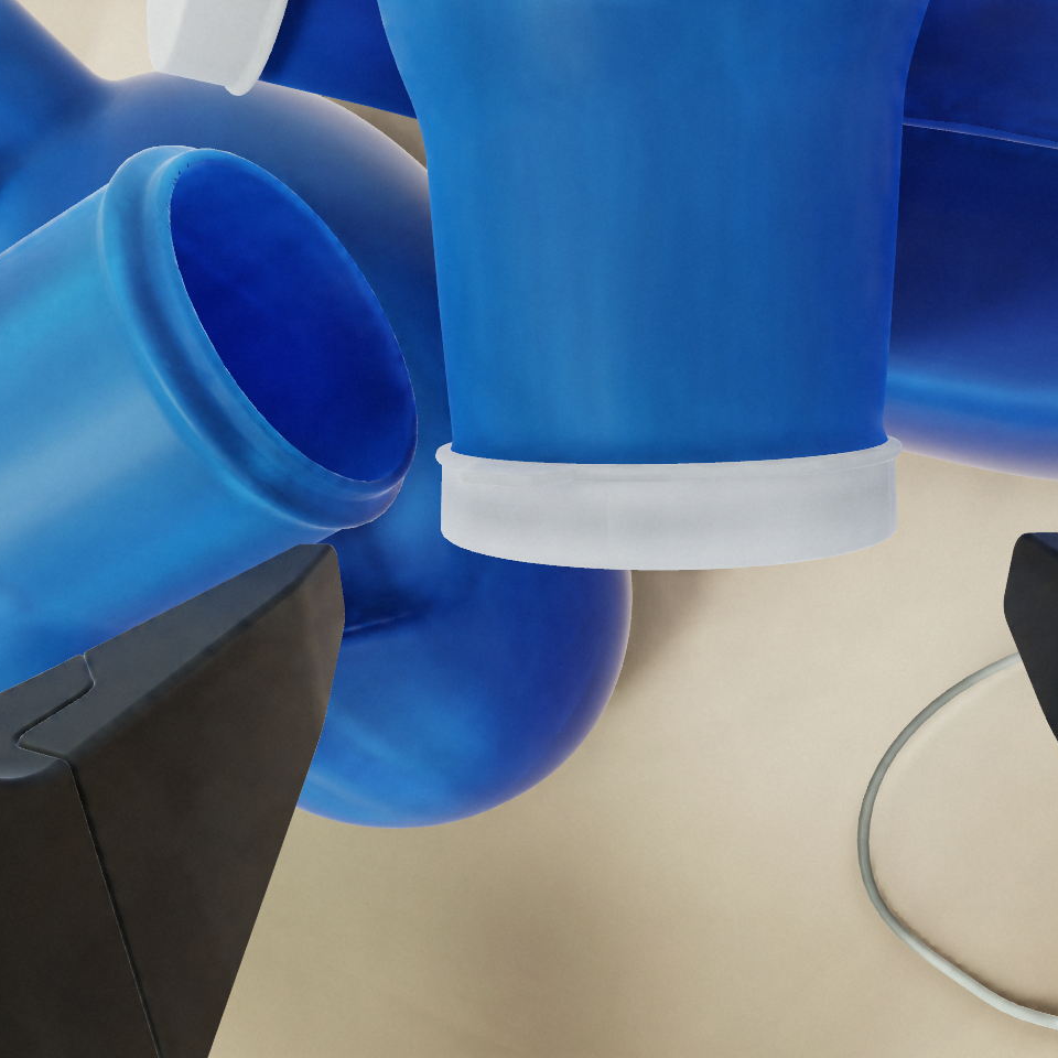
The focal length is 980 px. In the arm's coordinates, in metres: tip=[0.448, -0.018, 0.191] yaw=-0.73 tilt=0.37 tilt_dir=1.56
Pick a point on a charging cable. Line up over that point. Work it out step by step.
Charging cable: at (1008, 1010)
Where the gripper would land: (768, 440)
Offset right in the picture ~ 0.072 m
Offset up in the picture ~ -0.168 m
Picture right, in the arm's axes = (cos(yaw), sin(yaw)) = (cos(-0.73), sin(-0.73)) = (0.745, -0.667)
Picture up, in the arm's axes = (-sin(yaw), cos(yaw)) = (0.667, 0.745)
Move = offset right * picture right + offset up * picture up = 0.072 * (0.745, -0.667) + (-0.168) * (0.667, 0.745) = (-0.058, -0.173) m
Goal = tip + move = (0.448, -0.018) + (-0.058, -0.173) = (0.390, -0.191) m
Length of the move = sqrt((-0.058)**2 + (-0.173)**2) = 0.182 m
Already lined up (within 0.02 m)? 0.182 >= 0.02, so no
